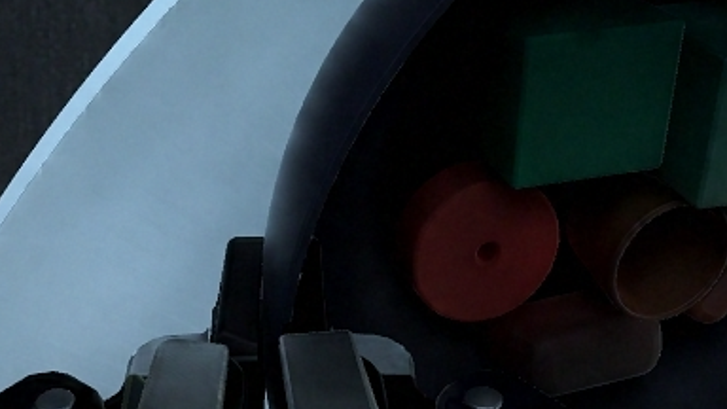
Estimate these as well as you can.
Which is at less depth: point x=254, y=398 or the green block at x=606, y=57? Looks like point x=254, y=398.
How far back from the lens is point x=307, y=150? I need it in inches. 5.8 in or so.
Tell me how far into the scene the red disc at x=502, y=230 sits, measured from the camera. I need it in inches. Estimated at 8.6 in.
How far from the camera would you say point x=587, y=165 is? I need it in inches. Depth: 8.0 in.
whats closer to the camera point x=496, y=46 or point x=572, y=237 Point x=496, y=46 is in front.
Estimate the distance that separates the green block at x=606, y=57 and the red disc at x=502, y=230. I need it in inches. Best guess: 1.8 in.
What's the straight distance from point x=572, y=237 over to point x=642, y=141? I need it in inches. Roughly 1.5 in in a straight line.
